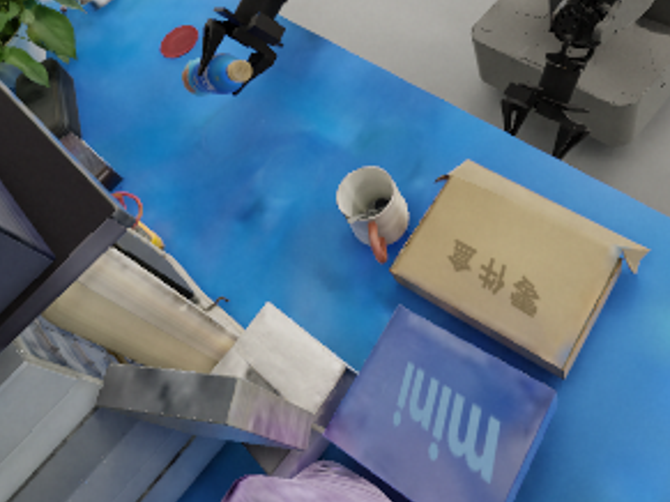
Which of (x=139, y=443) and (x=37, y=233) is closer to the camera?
(x=37, y=233)

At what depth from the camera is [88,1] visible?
4.288ft

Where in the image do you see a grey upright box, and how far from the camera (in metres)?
[160, 404], 0.577 metres

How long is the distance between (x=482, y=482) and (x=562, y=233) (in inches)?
11.55

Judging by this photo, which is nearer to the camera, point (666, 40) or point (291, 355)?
point (291, 355)

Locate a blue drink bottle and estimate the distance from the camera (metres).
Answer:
(215, 74), 0.839 metres

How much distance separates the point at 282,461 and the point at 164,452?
144 millimetres

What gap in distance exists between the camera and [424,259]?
79.0cm

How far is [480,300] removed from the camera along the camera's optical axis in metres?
0.748

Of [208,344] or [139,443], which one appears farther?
[208,344]

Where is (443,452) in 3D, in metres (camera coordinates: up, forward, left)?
(-0.197, 0.654, -0.110)

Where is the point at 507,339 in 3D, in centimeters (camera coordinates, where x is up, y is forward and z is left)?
(-9.8, 73.0, -20.1)

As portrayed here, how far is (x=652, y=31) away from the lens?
1473 millimetres

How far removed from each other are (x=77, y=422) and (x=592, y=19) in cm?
84.6

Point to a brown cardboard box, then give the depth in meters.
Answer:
(560,261), 0.726 meters

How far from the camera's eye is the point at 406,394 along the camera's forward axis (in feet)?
2.254

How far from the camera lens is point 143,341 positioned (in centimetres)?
68.4

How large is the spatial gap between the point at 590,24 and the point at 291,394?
0.675 m

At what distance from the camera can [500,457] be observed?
2.085ft

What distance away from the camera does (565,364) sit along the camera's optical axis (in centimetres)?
69.7
